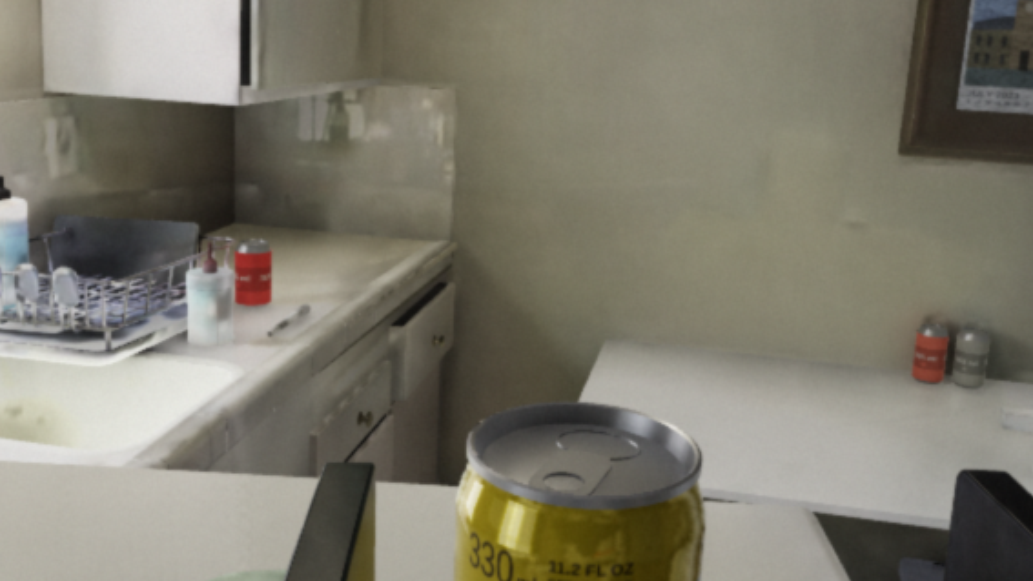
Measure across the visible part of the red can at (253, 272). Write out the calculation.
Actual span ≈ 12.8 cm
Edges: (253, 239), (253, 309)
Span in pixels = 309 - 239 = 70 px
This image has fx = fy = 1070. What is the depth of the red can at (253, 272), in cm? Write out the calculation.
Distance from the camera = focal length * actual span / span in pixels = 1070 * 12.8 / 70 = 195.7 cm
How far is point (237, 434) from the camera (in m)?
1.46
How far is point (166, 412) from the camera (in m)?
1.65
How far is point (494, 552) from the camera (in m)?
0.23
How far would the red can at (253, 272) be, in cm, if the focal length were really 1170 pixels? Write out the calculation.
Distance from the camera = focal length * actual span / span in pixels = 1170 * 12.8 / 70 = 213.9 cm
